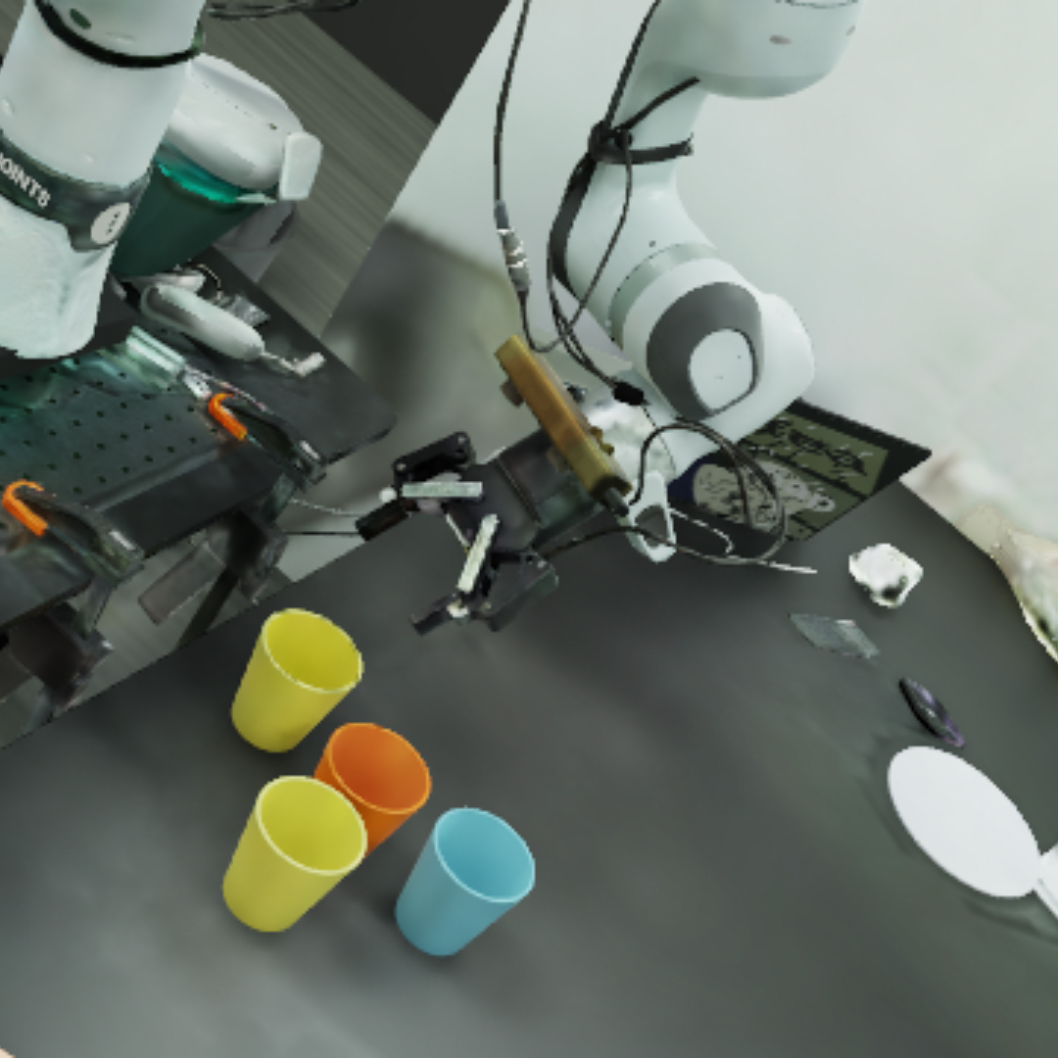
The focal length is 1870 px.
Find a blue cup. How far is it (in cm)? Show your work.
Position in the image: (445, 903)
Endpoints: (405, 934), (511, 829)
Size in the image = sqrt((511 - 405)**2 + (934 - 829)**2) = 149 px
Physical size ~ 10.2 cm
Distance = focal length * physical size / size in the image = 1870 * 10.2 / 149 = 128.0 cm
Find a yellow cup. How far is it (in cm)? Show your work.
Position in the image: (327, 659)
Endpoints: (271, 751), (325, 617)
Size in the image = sqrt((325 - 271)**2 + (751 - 617)**2) = 144 px
Physical size ~ 10.4 cm
Distance = focal length * physical size / size in the image = 1870 * 10.4 / 144 = 135.1 cm
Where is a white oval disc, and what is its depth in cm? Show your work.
Position in the image: (988, 821)
Endpoints: (896, 755), (1031, 890)
Size in the image = sqrt((1031 - 896)**2 + (890 - 755)**2) = 191 px
Physical size ~ 17.1 cm
Distance = focal length * physical size / size in the image = 1870 * 17.1 / 191 = 167.4 cm
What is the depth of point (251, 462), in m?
1.422
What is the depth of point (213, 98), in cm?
142.4
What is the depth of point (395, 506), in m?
1.349
